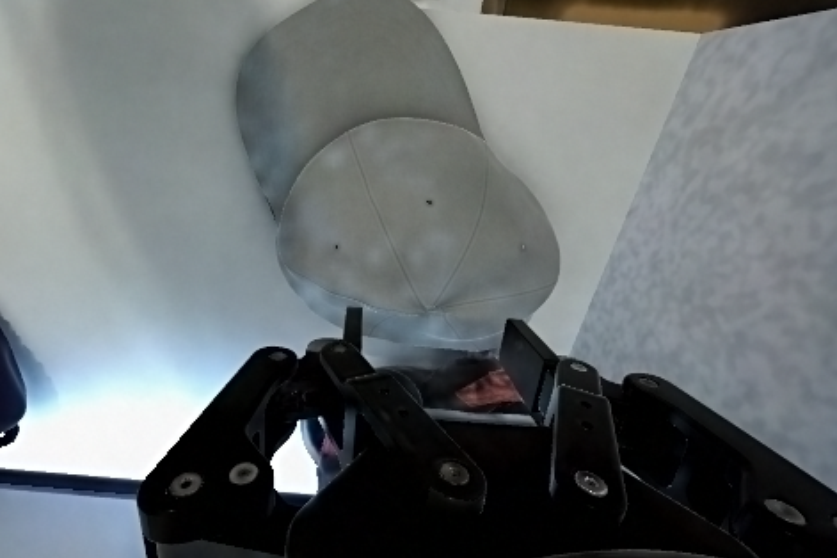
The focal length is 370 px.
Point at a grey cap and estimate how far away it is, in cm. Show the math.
Location: (322, 98)
Edge pixels: (283, 19), (477, 351)
Apparent size = √((477 − 283)² + (351 − 19)²) = 385 px
Actual size ≈ 25.1 cm
Distance from the camera = focal length × actual size ÷ apparent size = 370 × 25.1 ÷ 385 = 24.1 cm
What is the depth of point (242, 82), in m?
0.245
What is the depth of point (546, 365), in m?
0.126
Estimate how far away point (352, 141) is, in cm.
22.3
